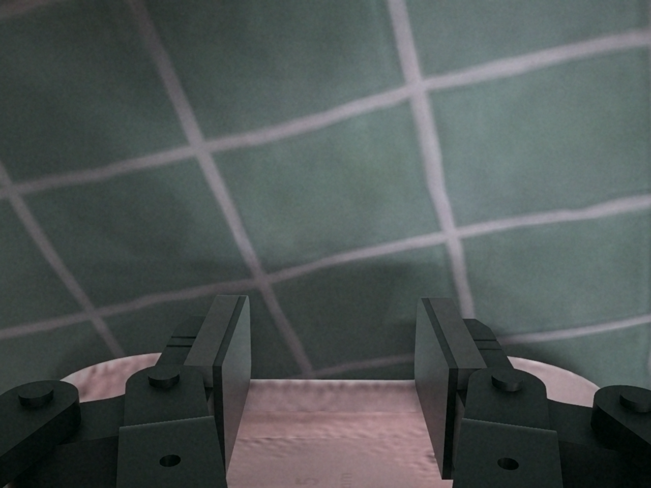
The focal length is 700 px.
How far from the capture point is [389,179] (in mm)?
160

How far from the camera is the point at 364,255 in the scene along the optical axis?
6.84 inches

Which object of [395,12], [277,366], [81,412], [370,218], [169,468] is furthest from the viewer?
[277,366]

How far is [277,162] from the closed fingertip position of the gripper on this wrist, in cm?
4.2

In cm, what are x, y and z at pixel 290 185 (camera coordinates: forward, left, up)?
(15.8, 0.8, 1.3)

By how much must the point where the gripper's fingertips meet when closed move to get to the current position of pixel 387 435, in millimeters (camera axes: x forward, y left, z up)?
(12, -13, -22)

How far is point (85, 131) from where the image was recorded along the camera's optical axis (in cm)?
15.2

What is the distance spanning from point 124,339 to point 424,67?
0.108m

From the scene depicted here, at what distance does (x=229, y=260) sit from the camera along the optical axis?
0.567 ft

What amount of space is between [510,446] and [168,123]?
0.099 m

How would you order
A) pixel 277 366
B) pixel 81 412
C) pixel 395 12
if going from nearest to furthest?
pixel 81 412, pixel 395 12, pixel 277 366

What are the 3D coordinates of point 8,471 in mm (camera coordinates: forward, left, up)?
(94, 42, -30)

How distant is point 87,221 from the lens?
16.7cm

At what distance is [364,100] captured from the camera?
14.8 centimetres

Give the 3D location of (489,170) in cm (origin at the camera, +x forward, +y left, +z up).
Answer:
(15.8, -3.7, 1.6)

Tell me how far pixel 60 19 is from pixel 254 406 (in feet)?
0.297

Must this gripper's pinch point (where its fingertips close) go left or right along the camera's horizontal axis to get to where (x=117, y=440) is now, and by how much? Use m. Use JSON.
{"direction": "left", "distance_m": 0.033}

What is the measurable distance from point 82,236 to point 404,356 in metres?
0.091

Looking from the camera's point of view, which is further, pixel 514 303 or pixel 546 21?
pixel 514 303

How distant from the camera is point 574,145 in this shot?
0.152 meters

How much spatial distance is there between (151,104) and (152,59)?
0.033 feet

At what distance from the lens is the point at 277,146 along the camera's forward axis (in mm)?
152

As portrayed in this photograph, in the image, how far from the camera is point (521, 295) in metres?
0.180

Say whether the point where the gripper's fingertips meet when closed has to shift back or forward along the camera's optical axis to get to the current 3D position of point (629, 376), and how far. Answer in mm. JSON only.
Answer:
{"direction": "forward", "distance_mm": 46}

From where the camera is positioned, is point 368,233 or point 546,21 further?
point 368,233

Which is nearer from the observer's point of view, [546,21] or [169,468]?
[169,468]

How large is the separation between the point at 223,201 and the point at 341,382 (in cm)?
5.0
